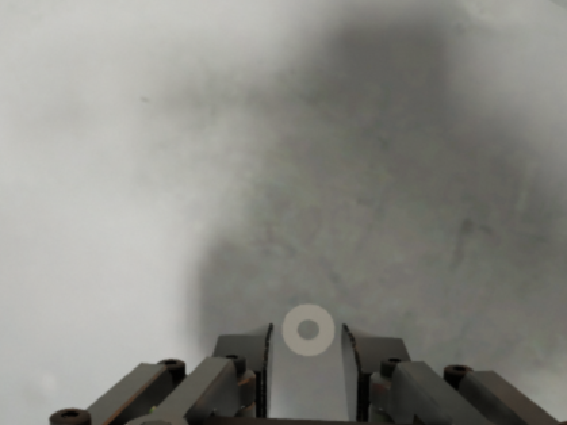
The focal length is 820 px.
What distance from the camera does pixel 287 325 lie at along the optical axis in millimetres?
247

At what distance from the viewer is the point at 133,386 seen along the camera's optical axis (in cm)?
14.6

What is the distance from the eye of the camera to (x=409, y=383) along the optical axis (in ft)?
0.505

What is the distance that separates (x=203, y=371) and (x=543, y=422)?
61 mm

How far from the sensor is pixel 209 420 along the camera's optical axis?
0.146 m

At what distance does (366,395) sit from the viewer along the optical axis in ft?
0.588

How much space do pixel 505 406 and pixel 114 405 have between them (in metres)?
0.067

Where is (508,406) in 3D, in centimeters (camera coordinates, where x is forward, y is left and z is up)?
(14.0, -3.8, -3.3)

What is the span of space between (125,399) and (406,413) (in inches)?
2.12

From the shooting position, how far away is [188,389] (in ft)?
0.476

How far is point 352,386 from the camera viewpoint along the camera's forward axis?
0.632ft

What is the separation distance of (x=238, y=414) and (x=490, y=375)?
0.171 ft

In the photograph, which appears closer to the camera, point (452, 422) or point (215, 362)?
point (452, 422)

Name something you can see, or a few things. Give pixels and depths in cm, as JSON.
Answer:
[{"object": "washer", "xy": [326, 322], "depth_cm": 24.7}]

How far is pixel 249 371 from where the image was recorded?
17.4cm

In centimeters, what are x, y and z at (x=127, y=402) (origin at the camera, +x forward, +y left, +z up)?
(13.9, 2.7, -3.3)
